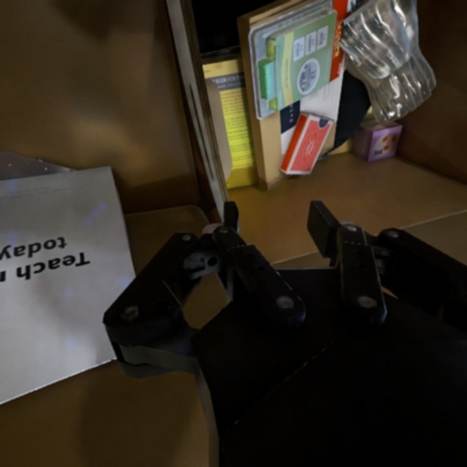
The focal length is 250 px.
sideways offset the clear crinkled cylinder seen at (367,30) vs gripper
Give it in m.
0.150 m to the right
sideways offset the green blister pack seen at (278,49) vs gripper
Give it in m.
0.025 m to the right
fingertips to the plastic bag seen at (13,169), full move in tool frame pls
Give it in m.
0.345 m to the left / 0.027 m down / 0.213 m forward
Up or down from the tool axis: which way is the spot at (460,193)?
down
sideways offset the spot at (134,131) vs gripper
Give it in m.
0.182 m to the left
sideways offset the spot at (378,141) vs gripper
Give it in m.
0.255 m to the right
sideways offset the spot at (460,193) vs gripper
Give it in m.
0.315 m to the right
